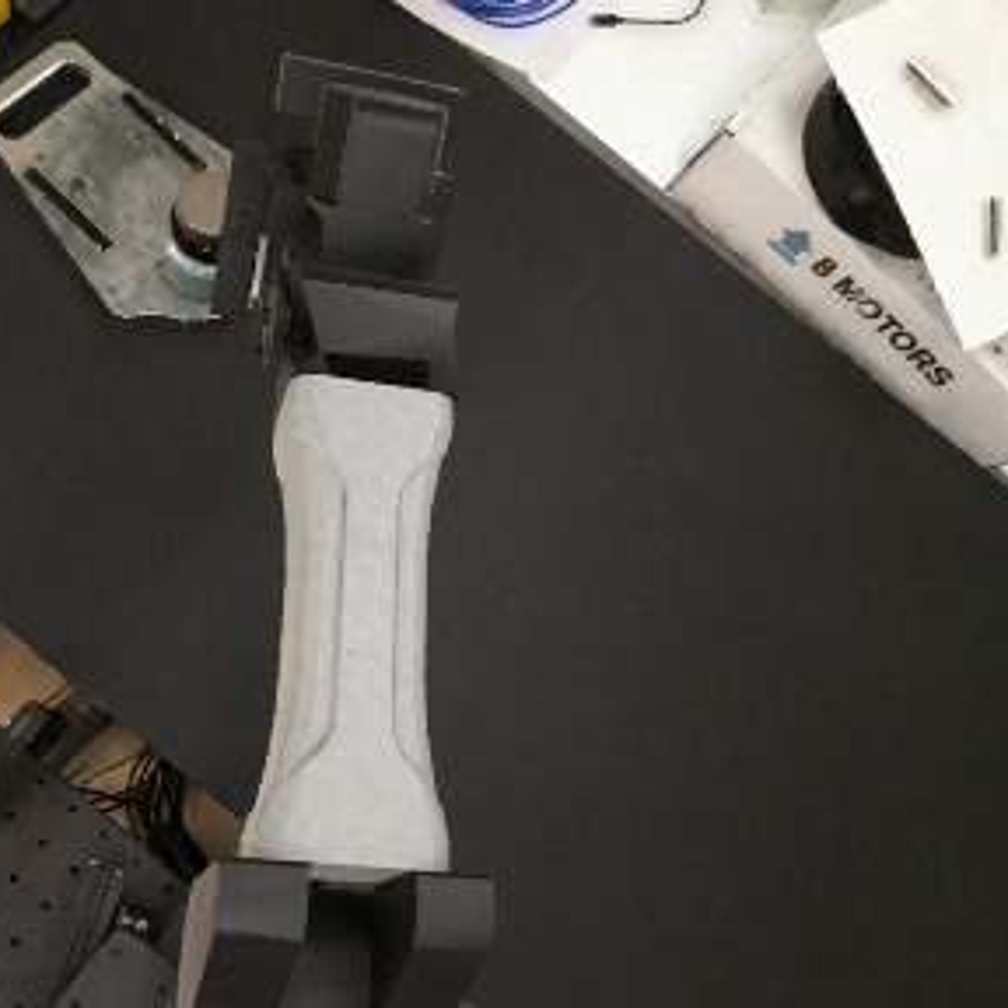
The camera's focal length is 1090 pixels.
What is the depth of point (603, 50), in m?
1.128
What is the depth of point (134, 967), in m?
0.726
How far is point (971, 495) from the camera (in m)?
1.056
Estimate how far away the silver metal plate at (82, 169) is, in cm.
98.3
